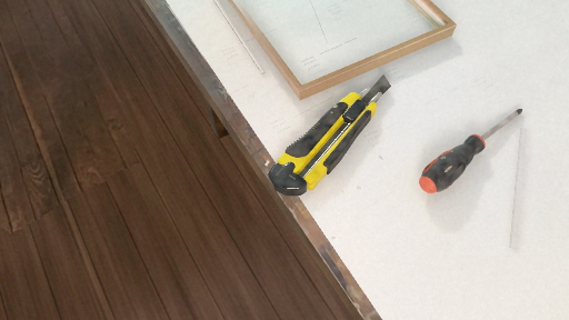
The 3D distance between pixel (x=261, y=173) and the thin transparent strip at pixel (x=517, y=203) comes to 25.3 centimetres.
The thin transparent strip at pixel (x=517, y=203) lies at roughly 50.1 centimetres from the camera.
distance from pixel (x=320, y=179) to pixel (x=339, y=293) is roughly 11.2 centimetres
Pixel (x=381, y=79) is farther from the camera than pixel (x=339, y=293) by 10.5 centimetres.
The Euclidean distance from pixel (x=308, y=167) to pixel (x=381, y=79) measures 14.5 centimetres.
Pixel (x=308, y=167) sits 52.5 centimetres from the camera.
